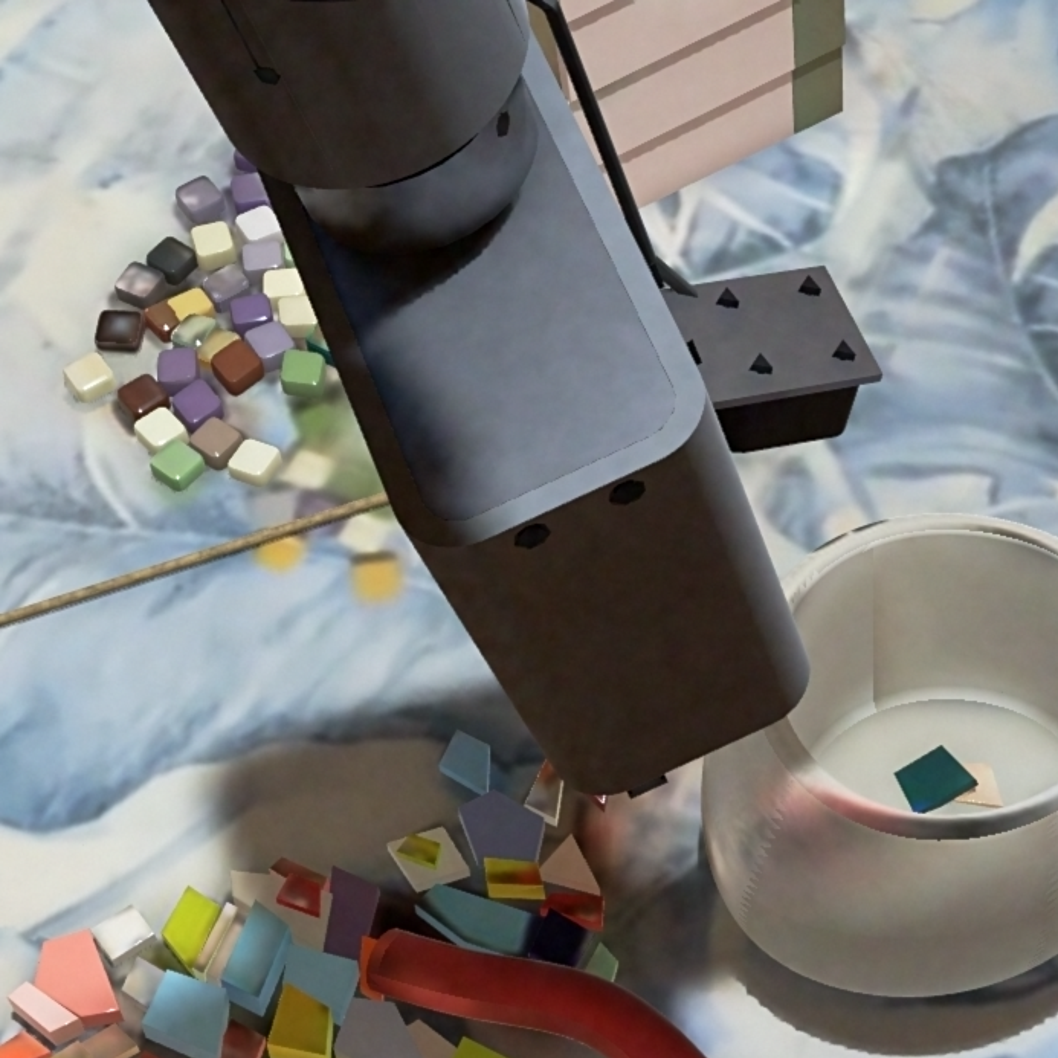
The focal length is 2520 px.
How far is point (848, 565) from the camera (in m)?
0.575
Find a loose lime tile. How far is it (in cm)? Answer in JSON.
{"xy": [183, 921], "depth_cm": 60.1}
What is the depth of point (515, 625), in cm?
36.5
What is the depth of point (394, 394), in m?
0.358
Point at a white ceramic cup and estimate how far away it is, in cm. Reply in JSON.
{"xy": [904, 596], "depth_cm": 59.4}
